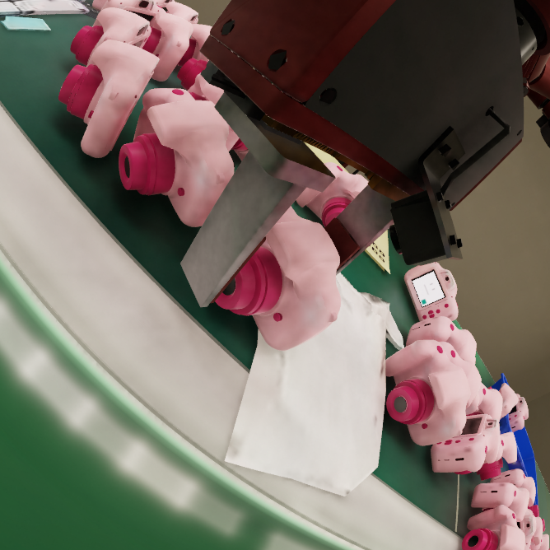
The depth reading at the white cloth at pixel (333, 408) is nineteen centimetres.
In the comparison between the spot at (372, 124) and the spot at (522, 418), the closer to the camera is the spot at (372, 124).
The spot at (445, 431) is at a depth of twenty centimetres.
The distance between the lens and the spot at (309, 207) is thirty-two centimetres.
